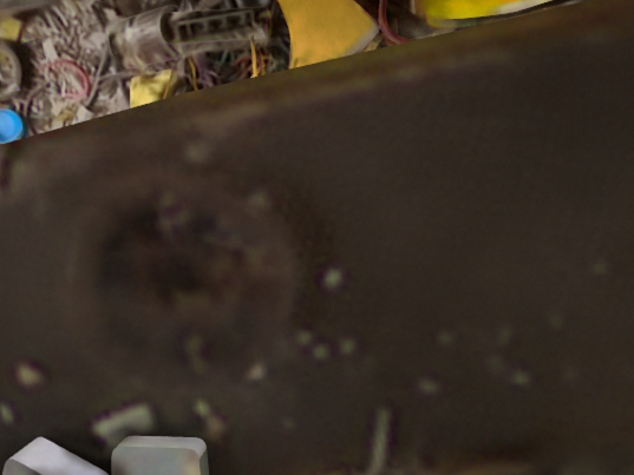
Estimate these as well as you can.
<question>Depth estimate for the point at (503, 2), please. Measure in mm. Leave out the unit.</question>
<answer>488</answer>
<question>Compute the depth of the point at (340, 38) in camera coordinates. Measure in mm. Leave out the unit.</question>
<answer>545</answer>
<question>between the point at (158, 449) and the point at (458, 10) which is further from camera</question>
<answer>point at (458, 10)</answer>
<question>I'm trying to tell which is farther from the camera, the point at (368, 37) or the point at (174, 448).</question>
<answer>point at (368, 37)</answer>
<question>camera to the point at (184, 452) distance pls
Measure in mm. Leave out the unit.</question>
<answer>123</answer>
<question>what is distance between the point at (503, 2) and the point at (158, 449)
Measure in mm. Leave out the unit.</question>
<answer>445</answer>
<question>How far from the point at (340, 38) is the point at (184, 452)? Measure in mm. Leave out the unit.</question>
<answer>465</answer>
